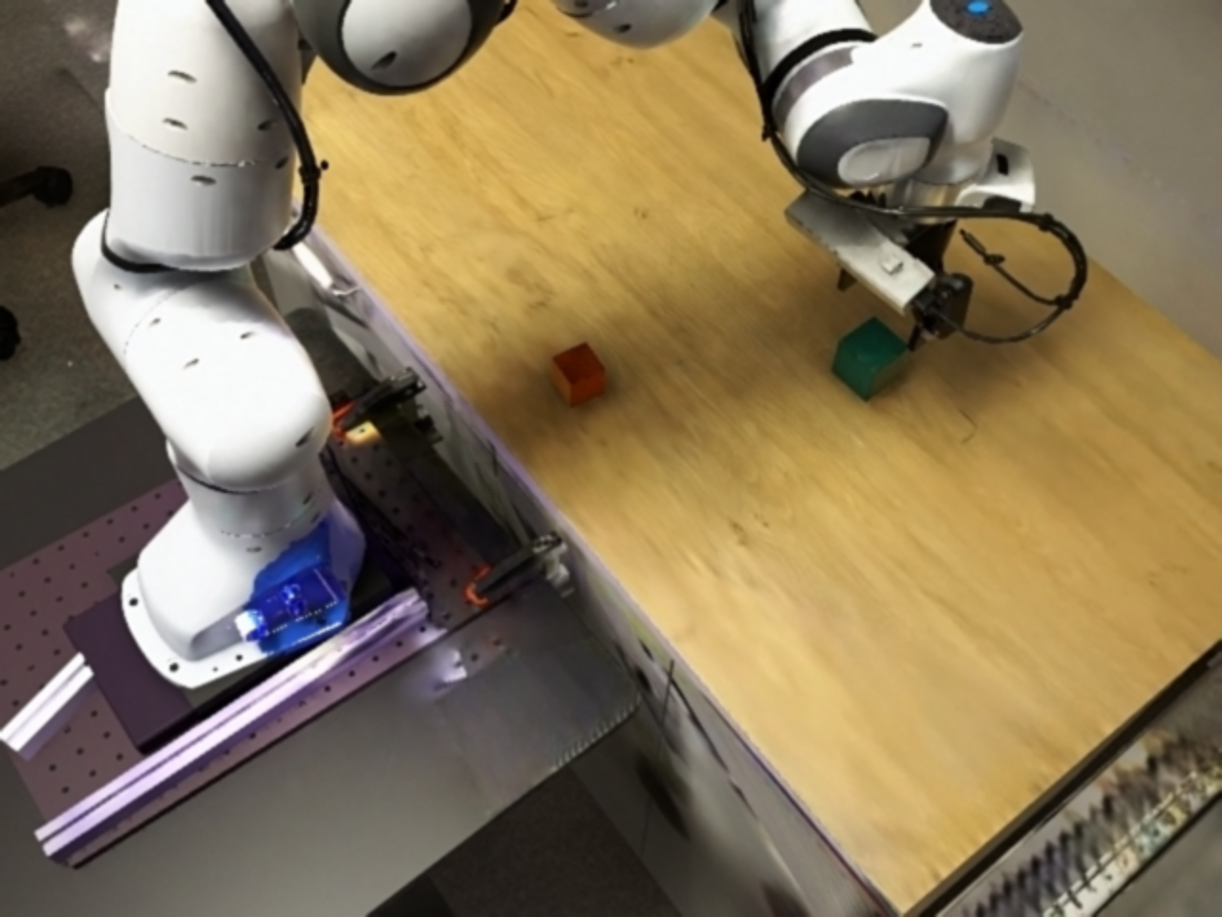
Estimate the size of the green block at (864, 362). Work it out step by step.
Real span ~ 7.0 cm
Edge pixels: (844, 383), (895, 332)
Span in the image = sqrt((895 - 844)**2 + (383 - 332)**2) = 72 px
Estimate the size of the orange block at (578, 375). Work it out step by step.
Real span ~ 5.4 cm
Edge pixels: (566, 349), (590, 399)
Span in the image = sqrt((590 - 566)**2 + (399 - 349)**2) = 55 px
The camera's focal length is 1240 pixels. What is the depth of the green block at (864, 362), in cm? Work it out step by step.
Depth = focal length * real span / span in the image = 1240 * 7.0 / 72 = 120.6 cm
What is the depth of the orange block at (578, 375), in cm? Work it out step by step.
Depth = focal length * real span / span in the image = 1240 * 5.4 / 55 = 121.7 cm
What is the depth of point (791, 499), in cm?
117.1
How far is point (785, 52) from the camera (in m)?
0.924
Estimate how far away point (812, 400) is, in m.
1.233
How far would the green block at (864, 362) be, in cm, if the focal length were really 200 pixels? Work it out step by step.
Depth = focal length * real span / span in the image = 200 * 7.0 / 72 = 19.4 cm
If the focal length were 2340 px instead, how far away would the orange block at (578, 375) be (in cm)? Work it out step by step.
Depth = focal length * real span / span in the image = 2340 * 5.4 / 55 = 229.7 cm
